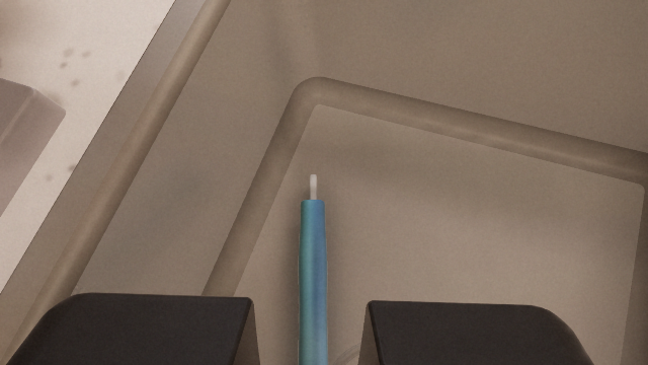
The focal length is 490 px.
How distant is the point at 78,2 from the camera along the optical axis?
155 millimetres

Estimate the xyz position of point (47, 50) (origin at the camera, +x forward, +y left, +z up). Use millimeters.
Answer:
(148, 83, 40)

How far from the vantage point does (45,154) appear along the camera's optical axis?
133 mm

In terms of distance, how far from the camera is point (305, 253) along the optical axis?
6.53 inches

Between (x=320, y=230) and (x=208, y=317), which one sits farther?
(x=320, y=230)

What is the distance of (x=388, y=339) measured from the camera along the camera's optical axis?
4.4 cm

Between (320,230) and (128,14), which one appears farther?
(320,230)

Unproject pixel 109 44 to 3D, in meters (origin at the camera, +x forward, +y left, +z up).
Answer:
(0.146, 0.063, 0.041)

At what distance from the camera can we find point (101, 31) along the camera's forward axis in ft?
0.488

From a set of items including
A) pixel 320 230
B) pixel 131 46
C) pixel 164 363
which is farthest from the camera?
pixel 320 230

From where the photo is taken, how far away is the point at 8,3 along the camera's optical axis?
0.520ft

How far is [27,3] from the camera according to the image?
0.157 meters

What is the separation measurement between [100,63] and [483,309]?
0.438ft

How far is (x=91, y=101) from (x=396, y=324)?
122 millimetres

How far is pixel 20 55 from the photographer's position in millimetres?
149

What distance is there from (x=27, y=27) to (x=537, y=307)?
0.165 meters

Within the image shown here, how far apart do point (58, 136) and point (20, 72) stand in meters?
0.028
